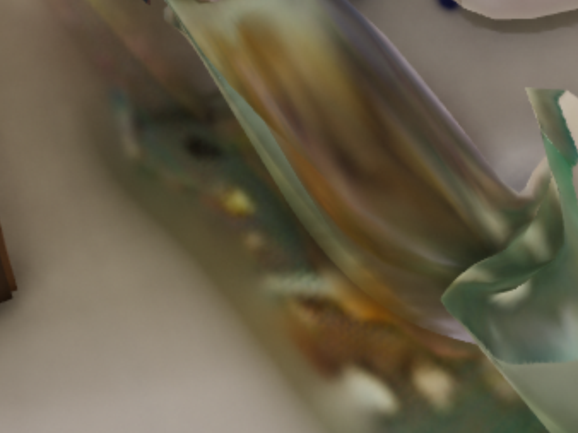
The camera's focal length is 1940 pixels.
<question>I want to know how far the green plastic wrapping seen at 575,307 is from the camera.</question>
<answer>672 mm</answer>
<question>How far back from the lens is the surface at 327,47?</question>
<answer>735 mm</answer>
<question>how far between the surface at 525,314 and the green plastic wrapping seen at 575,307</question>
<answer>17 mm</answer>
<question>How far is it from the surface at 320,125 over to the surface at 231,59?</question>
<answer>42 mm</answer>
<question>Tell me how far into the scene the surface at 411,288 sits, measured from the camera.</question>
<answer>736 mm</answer>
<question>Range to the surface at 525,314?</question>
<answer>676 mm</answer>
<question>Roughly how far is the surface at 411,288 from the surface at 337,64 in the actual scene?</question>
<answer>90 mm</answer>
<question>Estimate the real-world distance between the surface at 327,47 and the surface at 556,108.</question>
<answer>91 mm</answer>
